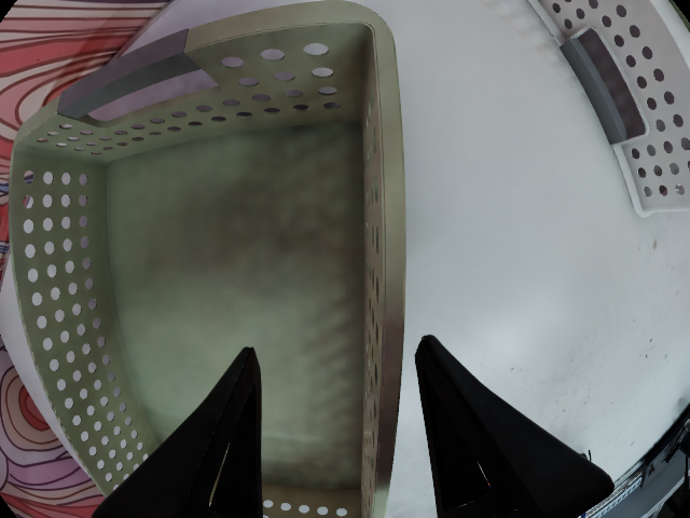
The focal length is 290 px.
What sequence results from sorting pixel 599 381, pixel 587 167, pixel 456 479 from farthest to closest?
1. pixel 599 381
2. pixel 587 167
3. pixel 456 479

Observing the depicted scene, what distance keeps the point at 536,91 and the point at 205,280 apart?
242 millimetres

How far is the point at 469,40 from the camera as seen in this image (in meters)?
0.132

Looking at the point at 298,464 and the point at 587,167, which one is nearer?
the point at 587,167

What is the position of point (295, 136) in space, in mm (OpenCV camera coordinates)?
(-27, -67, 147)

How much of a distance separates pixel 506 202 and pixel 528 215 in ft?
0.058

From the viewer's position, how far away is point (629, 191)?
0.435ft

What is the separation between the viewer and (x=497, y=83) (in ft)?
0.443

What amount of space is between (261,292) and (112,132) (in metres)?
0.129

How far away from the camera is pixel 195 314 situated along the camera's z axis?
0.167 m

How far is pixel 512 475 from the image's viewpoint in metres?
0.038

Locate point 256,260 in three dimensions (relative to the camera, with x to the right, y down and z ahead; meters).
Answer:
(-0.051, 0.001, 0.159)

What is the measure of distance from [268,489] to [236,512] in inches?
6.32

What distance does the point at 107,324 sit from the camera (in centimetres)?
16.1

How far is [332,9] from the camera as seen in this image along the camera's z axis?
6.1 cm

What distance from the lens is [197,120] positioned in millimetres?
122
